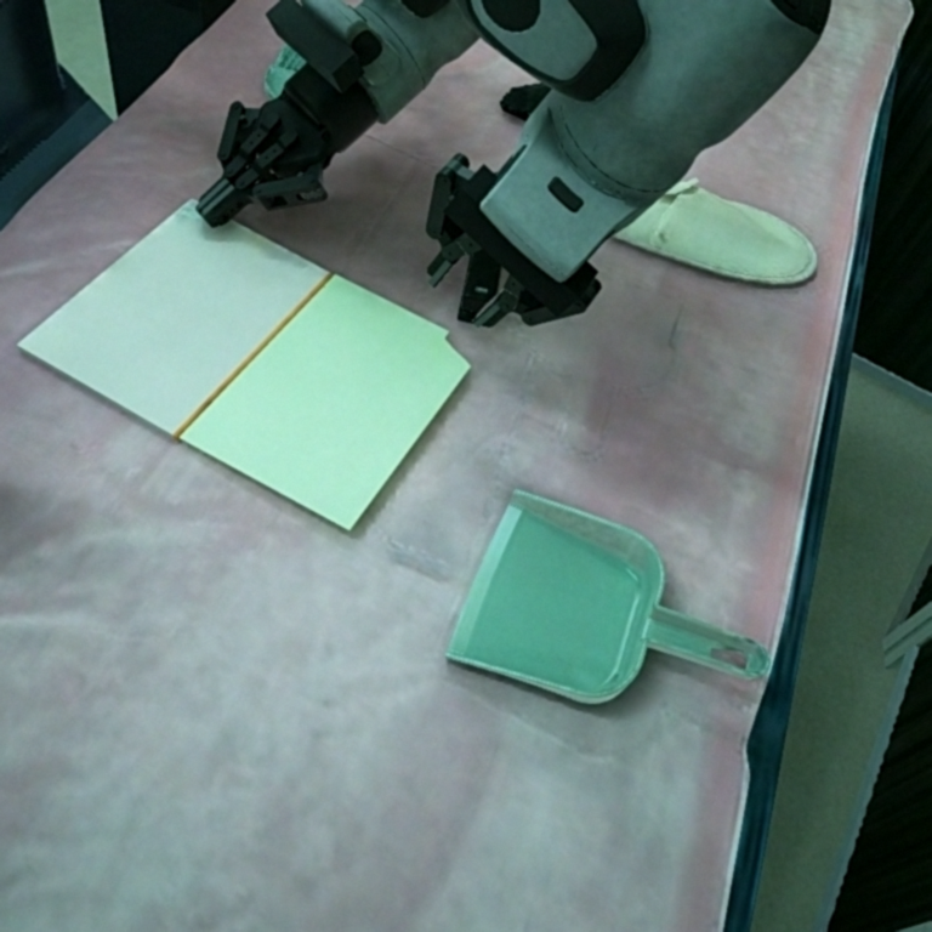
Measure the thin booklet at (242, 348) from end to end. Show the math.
Physical size ~ 29.9 cm
Endpoints: (100, 275), (416, 439)
Size in the image = sqrt((416 - 100)**2 + (439 - 275)**2) = 356 px
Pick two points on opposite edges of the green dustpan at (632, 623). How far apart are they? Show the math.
Physical size ~ 21.1 cm
Endpoints: (478, 572), (769, 669)
Size in the image = sqrt((769 - 478)**2 + (669 - 572)**2) = 307 px
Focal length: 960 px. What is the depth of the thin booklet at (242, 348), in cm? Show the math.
Distance = focal length * physical size / size in the image = 960 * 29.9 / 356 = 80.6 cm
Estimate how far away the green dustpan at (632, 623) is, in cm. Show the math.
Distance = focal length * physical size / size in the image = 960 * 21.1 / 307 = 66.0 cm
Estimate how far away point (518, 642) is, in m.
0.68
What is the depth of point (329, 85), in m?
0.81
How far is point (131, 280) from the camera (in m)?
0.80
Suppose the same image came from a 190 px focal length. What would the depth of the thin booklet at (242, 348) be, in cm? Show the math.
Distance = focal length * physical size / size in the image = 190 * 29.9 / 356 = 16.0 cm
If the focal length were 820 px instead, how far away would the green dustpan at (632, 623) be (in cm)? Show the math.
Distance = focal length * physical size / size in the image = 820 * 21.1 / 307 = 56.4 cm
